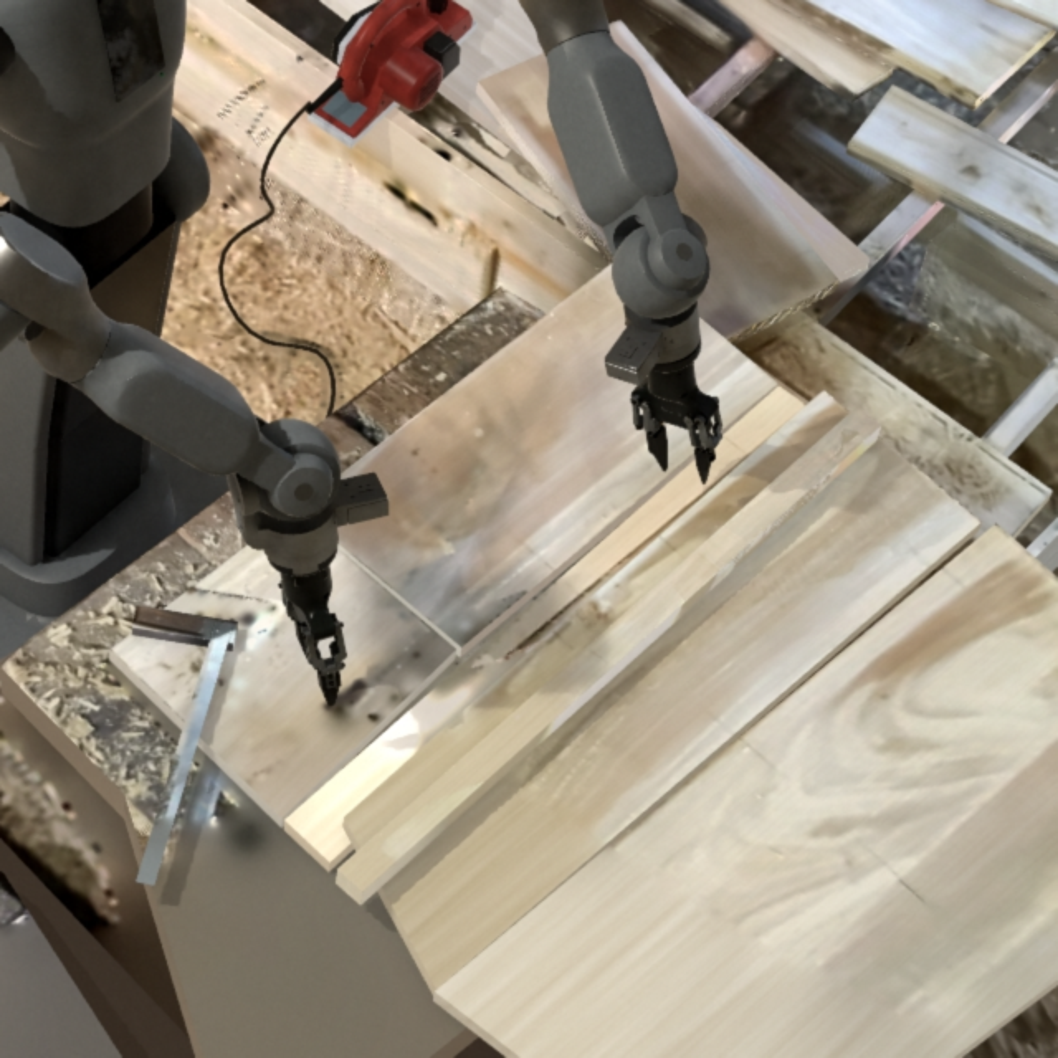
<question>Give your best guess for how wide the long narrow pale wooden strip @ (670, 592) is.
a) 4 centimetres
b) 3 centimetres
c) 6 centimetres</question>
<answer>a) 4 centimetres</answer>
